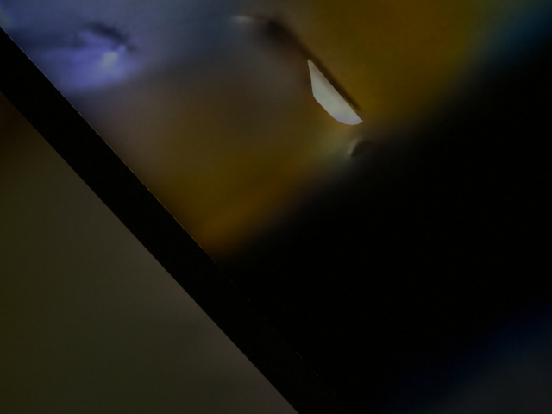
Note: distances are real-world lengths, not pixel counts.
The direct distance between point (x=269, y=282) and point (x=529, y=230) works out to 0.56 meters.
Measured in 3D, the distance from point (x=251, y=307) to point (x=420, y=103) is 0.59 meters.
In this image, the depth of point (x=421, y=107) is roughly 3.86 meters.
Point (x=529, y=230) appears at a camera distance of 3.99 meters.
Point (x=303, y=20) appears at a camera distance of 3.77 meters.
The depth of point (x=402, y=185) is 3.94 meters.
